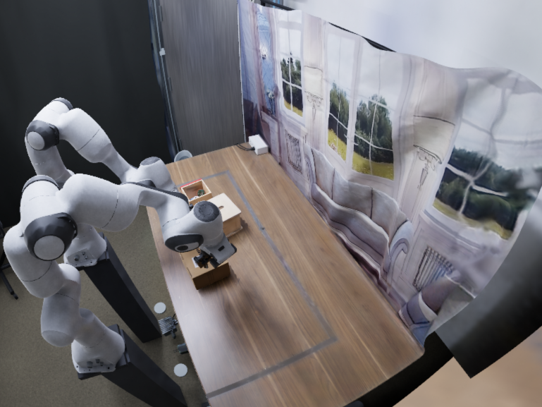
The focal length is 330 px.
<question>Can you tell if the spot at pixel (254, 217) is more than 0.83 metres away from the camera? Write 1 for yes and 0 for no.</question>
<answer>1</answer>
<question>Can you tell how far the spot at pixel (272, 47) is from the camera in m?</question>
<answer>1.35</answer>
<question>ok so the spot at pixel (96, 111) and the spot at pixel (514, 291), which one is further away from the camera in this shot</question>
<answer>spot at pixel (96, 111)</answer>
<question>How far does the spot at pixel (175, 25) lie from the point of view of this shot in m?</question>
<answer>2.30</answer>
